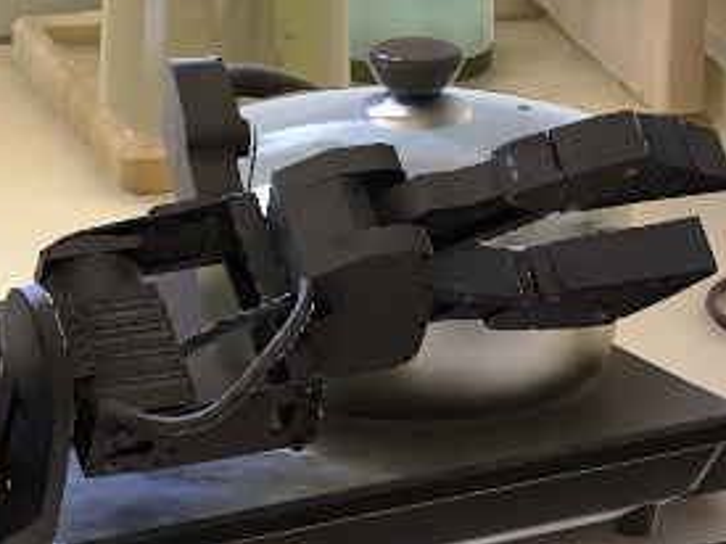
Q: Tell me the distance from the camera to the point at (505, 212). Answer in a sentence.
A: The point at (505, 212) sits about 2.42m away.
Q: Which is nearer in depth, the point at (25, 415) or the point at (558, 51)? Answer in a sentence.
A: The point at (25, 415) sits closer.
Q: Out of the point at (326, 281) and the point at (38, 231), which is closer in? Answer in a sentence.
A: The point at (326, 281) is in front.
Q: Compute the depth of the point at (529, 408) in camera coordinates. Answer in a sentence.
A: It's roughly 2.70m from the lens.
